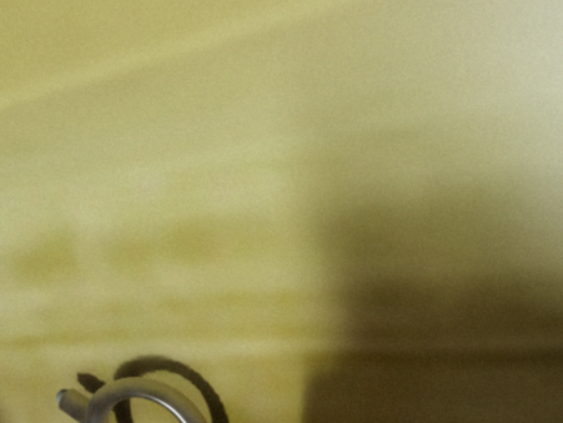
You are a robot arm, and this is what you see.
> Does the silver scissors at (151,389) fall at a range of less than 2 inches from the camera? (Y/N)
N
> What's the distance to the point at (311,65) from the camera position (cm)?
approx. 9.9 centimeters
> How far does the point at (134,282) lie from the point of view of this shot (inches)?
approx. 5.1 inches
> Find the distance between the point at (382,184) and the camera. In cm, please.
approx. 10.1 centimeters
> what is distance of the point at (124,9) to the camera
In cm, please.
approx. 10.9 centimeters
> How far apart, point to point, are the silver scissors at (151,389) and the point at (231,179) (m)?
approx. 0.039 meters
